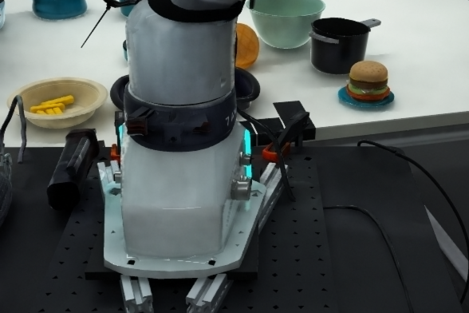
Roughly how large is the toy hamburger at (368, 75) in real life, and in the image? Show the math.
Real size ≈ 7.6 cm
Edges: (368, 60), (368, 103)
Size in the image = 103 − 60 = 43 px
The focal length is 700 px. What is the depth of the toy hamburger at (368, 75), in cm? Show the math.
Distance = focal length × real size ÷ size in the image = 700 × 7.6 ÷ 43 = 123.7 cm
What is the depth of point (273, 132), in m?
1.15
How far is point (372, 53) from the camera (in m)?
1.48
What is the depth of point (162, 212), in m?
0.69
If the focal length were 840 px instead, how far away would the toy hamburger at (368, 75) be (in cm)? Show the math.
Distance = focal length × real size ÷ size in the image = 840 × 7.6 ÷ 43 = 148.5 cm
